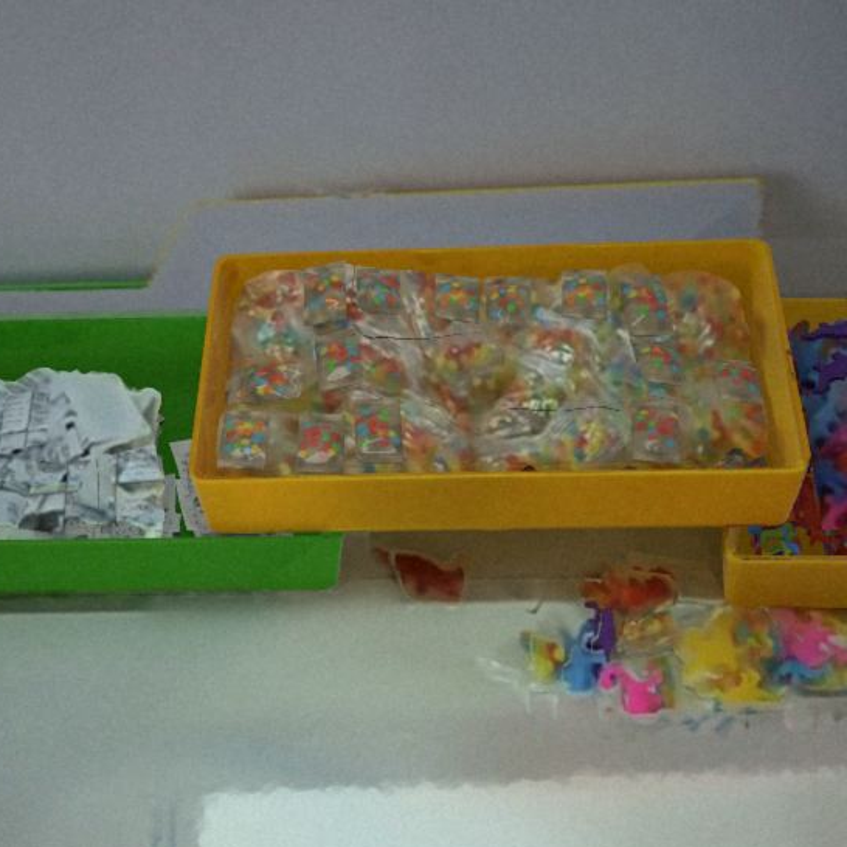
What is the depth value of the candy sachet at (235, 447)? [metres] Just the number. 0.814
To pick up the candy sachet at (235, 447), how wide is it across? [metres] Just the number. 0.018
